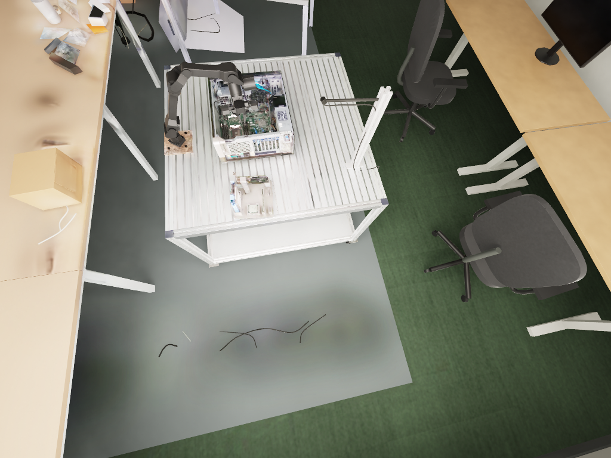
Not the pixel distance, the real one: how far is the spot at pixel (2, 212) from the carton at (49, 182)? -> 1.3 ft
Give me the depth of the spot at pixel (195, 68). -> 3.4 ft
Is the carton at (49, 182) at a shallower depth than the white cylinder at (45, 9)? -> yes
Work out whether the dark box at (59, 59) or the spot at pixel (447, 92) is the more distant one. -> the spot at pixel (447, 92)
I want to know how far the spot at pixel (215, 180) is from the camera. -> 4.4 ft
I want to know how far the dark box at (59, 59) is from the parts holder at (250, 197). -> 5.5 ft
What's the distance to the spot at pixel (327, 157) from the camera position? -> 4.7 ft
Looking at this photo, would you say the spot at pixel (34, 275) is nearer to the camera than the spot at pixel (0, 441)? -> no
